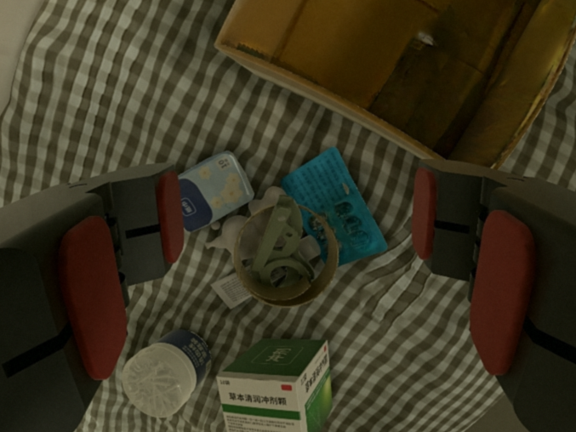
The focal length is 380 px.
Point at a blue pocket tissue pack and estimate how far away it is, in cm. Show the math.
Position in the image: (210, 184)
Edges: (194, 165), (223, 215)
Size in pixels = √((223 - 194)² + (215 - 165)²) = 58 px
Physical size ≈ 5.0 cm
Distance from the camera = focal length · physical size / size in pixels = 380 · 5.0 / 58 = 32.8 cm
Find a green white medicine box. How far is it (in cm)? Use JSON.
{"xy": [262, 396], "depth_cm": 27.3}
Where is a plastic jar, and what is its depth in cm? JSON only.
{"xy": [149, 382], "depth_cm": 30.7}
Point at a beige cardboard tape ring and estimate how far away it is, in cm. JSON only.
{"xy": [275, 298], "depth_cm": 30.2}
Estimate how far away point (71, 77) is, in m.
0.256
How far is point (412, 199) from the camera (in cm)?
30.0
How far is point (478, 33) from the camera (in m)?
0.251
